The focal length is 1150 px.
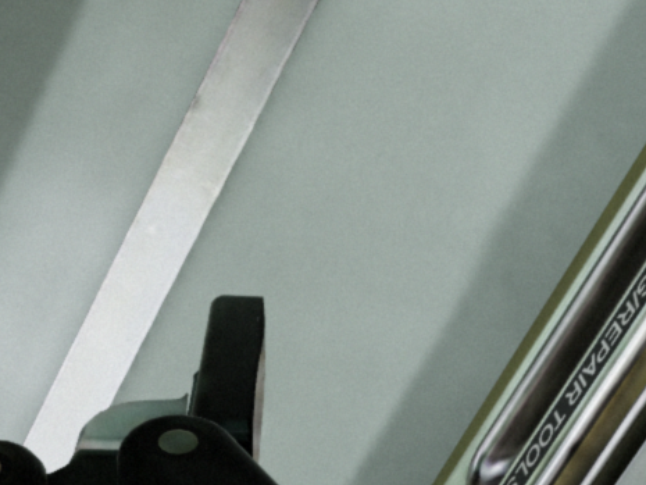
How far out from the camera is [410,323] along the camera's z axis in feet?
1.570

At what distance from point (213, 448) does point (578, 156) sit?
1.195ft

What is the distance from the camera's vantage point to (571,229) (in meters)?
0.467

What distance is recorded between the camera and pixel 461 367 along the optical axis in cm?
48.7

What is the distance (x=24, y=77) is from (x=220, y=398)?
12.99 inches

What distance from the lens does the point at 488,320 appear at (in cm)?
48.0

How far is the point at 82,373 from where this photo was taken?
0.476 metres

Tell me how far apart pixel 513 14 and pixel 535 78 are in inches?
1.05

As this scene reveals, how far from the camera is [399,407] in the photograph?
0.493 metres

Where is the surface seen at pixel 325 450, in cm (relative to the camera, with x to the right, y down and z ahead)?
(0.1, 9.0, 49.8)

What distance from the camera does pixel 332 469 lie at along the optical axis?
50.2 cm

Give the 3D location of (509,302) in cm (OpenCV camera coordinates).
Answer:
(7.7, 2.5, 47.8)

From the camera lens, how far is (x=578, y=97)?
1.468 ft

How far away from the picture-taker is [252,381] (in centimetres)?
13.2

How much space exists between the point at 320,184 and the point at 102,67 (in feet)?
0.313

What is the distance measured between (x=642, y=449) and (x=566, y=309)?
64 millimetres

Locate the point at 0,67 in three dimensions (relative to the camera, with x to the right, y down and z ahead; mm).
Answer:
(-121, -66, 430)

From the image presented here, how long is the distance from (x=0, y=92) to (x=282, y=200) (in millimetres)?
116
